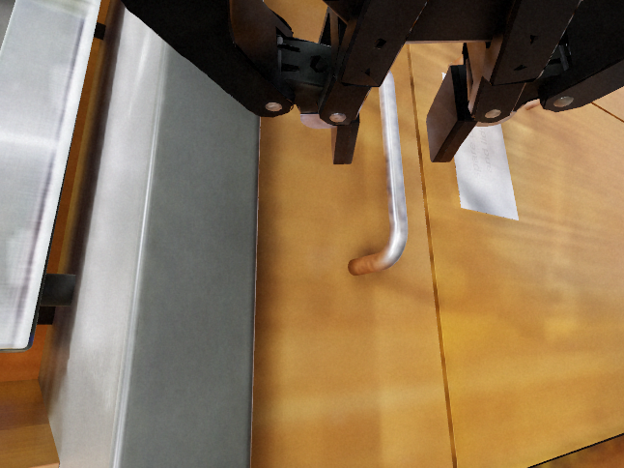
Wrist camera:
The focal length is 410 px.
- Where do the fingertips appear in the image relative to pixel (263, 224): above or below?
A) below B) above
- B)
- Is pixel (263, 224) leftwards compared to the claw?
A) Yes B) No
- A)
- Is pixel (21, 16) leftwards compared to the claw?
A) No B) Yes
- B)
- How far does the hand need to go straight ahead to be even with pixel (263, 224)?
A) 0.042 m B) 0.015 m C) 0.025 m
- B)
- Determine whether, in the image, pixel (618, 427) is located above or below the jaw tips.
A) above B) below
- B)
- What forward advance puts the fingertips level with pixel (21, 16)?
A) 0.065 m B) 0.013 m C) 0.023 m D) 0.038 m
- A)
